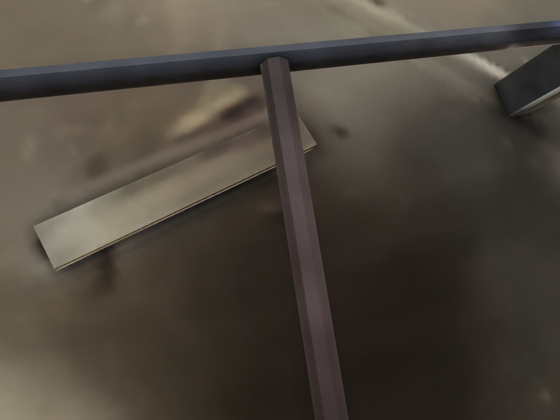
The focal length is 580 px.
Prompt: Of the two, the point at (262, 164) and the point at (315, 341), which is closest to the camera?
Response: the point at (315, 341)

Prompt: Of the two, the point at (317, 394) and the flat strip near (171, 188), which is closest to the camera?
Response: the point at (317, 394)

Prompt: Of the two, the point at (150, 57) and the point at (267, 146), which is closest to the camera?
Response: the point at (150, 57)

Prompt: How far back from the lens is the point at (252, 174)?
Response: 23.2cm

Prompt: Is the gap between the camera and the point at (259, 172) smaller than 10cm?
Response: no

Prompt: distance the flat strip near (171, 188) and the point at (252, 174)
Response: 3.3cm

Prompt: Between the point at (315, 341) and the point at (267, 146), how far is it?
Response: 11.8cm

